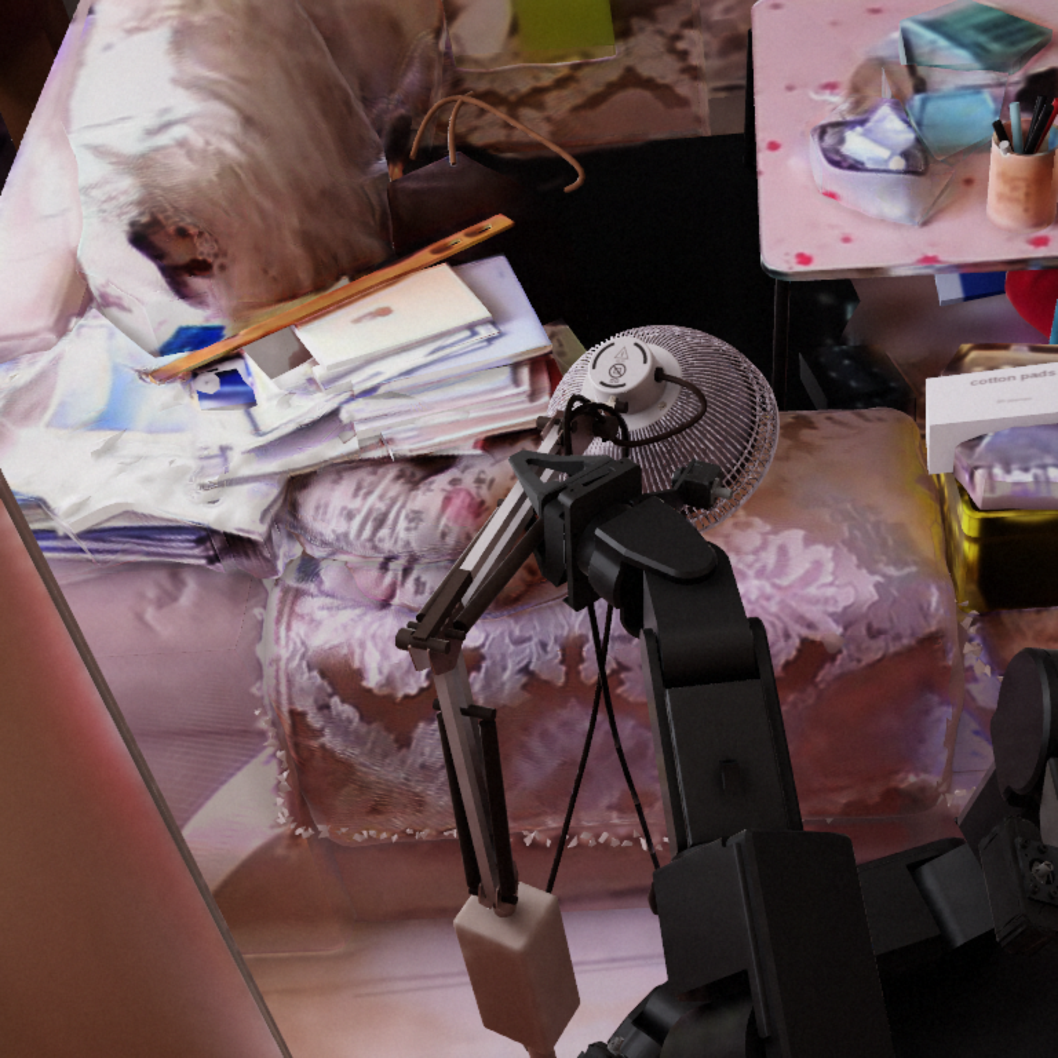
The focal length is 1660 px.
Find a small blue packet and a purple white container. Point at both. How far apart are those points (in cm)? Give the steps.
Small blue packet: pixel (241, 393), depth ~ 169.8 cm
Purple white container: pixel (887, 174), depth ~ 178.7 cm
Gap in the image plane ~ 72.2 cm
Depth gap = 178.7 - 169.8 = 8.9 cm
Straight-line distance = sqrt(gap in the image plane**2 + depth gap**2) = sqrt(72.2**2 + 8.9**2) = 72.7 cm
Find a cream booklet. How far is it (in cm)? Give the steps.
Location: (389, 320)
Edges: (303, 342), (470, 291)
Size in the image = sqrt((470 - 303)**2 + (342 - 291)**2) = 175 px
Actual size ~ 18.8 cm
Depth = focal length * actual size / size in the image = 1660 * 18.8 / 175 = 178.3 cm
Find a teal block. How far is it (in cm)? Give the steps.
Location: (988, 35)
Edges: (899, 29), (1048, 43)
Size in the image = sqrt((1048 - 899)**2 + (43 - 29)**2) = 150 px
Actual size ~ 17.9 cm
Depth = focal length * actual size / size in the image = 1660 * 17.9 / 150 = 198.1 cm
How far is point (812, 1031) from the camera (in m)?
0.901
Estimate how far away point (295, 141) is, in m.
1.982
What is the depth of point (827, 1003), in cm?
91.5
